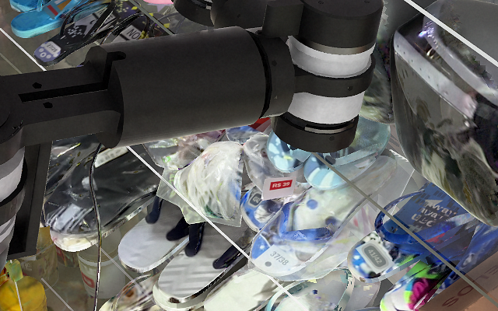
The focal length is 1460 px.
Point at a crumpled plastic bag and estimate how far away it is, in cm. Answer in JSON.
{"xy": [215, 190], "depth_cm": 189.0}
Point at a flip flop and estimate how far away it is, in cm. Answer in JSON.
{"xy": [82, 238], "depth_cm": 229.2}
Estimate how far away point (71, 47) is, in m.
2.098
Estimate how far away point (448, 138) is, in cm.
144.7
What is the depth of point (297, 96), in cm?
121.3
